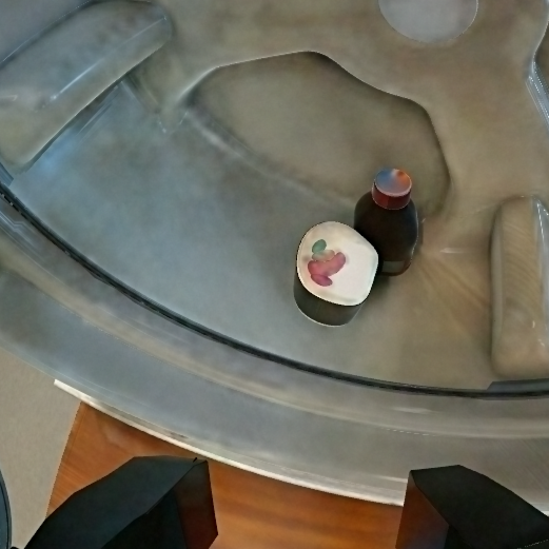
(1) Fingertips to pixel (335, 329), what's the distance? Report lengths in inches. Digits only.
Solution: 3.3
(2) How far left/right, up/down and in/out from the fingertips is pixel (122, 170)? Report lengths in inches.
Solution: left 2.8, up 3.6 and forward 2.0
